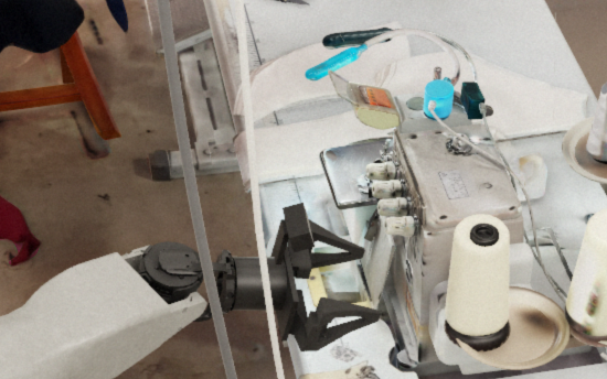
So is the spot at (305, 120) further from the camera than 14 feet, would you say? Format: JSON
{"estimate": false}
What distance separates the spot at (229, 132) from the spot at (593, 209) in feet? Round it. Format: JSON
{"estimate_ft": 5}
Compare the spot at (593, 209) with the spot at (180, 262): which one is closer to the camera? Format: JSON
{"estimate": "spot at (180, 262)"}
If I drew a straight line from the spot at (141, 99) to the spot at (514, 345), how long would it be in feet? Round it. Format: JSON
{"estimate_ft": 7}
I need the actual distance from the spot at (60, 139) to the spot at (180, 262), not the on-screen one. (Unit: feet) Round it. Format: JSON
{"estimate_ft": 6}
